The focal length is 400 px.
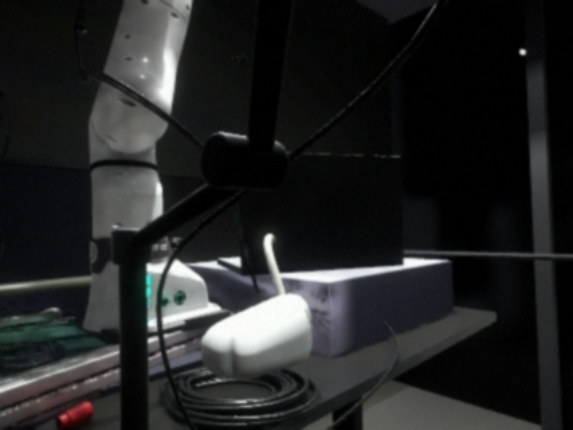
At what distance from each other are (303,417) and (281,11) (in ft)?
1.419

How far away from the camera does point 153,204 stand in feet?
2.099

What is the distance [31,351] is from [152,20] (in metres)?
0.562

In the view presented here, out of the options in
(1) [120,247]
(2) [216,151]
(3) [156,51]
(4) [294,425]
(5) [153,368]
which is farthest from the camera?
(3) [156,51]

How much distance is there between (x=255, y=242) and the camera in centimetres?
75.0

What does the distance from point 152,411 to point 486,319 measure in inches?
28.55

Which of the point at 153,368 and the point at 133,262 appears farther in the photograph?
the point at 153,368

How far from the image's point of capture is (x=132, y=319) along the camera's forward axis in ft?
1.025

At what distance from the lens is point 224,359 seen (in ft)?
1.632

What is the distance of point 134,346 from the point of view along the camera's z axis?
12.30 inches

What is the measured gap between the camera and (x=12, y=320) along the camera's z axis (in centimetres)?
64.9

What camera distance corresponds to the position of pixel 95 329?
23.31 inches

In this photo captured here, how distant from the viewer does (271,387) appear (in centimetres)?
51.4

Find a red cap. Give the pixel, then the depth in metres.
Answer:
(79, 415), 0.432 metres

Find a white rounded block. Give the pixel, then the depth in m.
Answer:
(269, 348), 0.510 m

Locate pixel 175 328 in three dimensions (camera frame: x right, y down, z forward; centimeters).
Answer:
(-17.4, 17.7, 62.3)

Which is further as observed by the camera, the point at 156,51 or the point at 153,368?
the point at 156,51

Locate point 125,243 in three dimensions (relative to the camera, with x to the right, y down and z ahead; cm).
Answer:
(-12.5, 2.2, 30.8)

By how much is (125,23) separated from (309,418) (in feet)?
2.086
